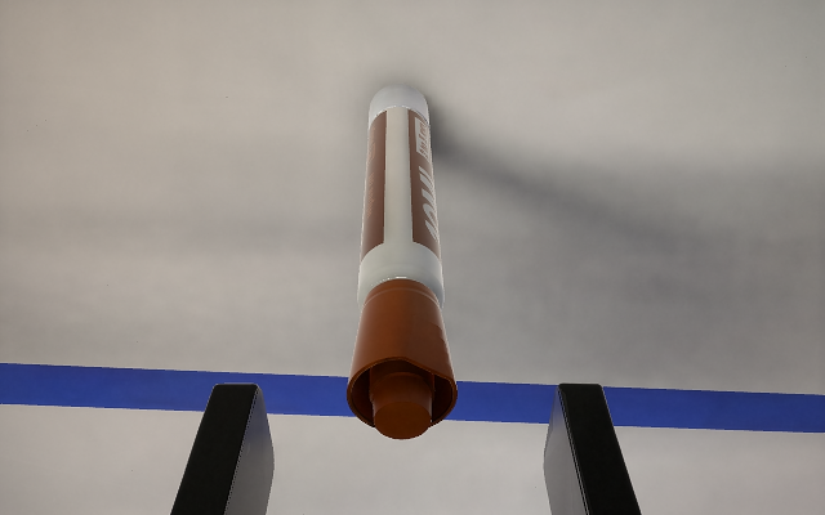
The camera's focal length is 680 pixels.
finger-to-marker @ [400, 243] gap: 0.035 m
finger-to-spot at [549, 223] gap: 0.132 m
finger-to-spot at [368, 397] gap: 0.009 m
